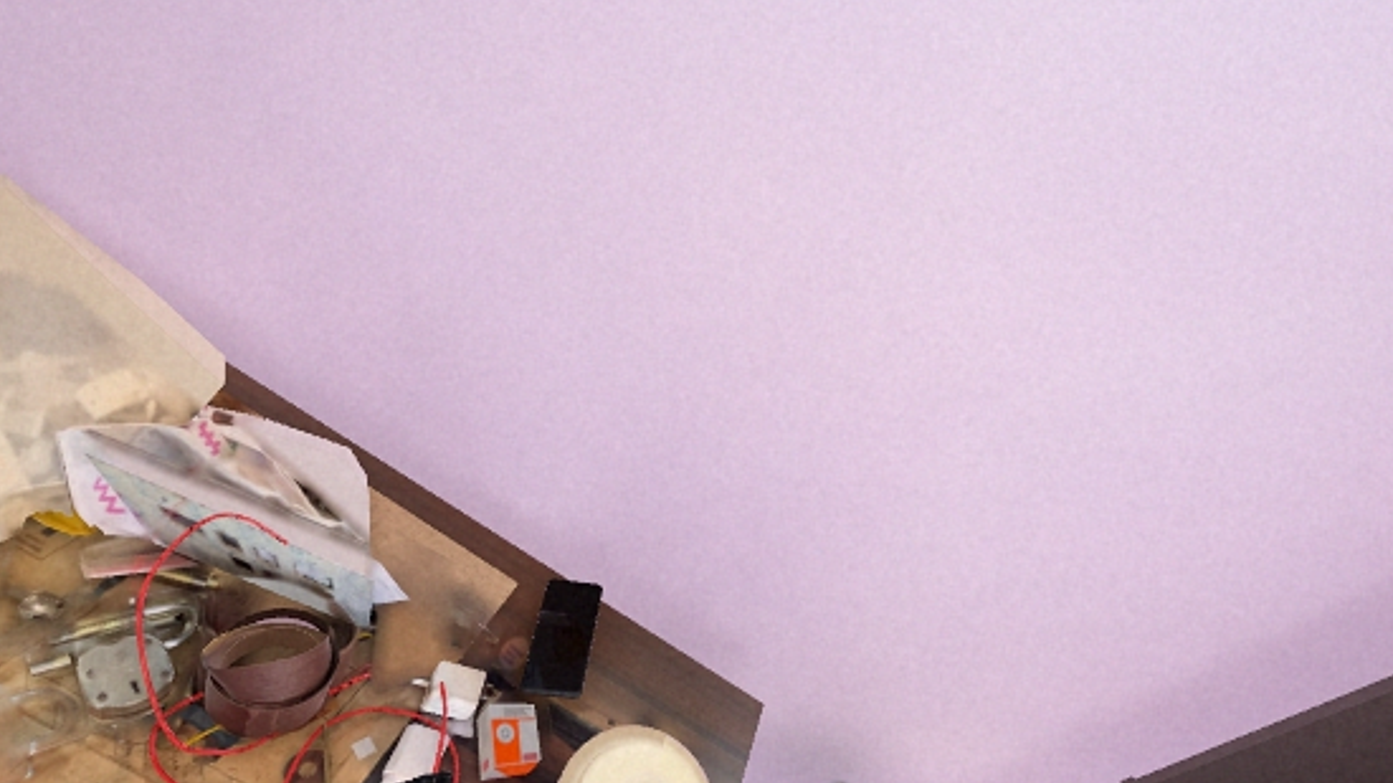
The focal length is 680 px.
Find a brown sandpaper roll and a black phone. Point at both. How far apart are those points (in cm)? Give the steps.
Brown sandpaper roll: pixel (274, 687), depth ~ 67.2 cm
Black phone: pixel (573, 622), depth ~ 93.9 cm
Gap across the image ~ 21.9 cm
Depth gap = 93.9 - 67.2 = 26.7 cm
Distance = sqrt(gap across the image**2 + depth gap**2) = sqrt(21.9**2 + 26.7**2) = 34.5 cm
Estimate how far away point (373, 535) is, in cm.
91.5
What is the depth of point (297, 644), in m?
0.770
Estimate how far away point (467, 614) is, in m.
0.916
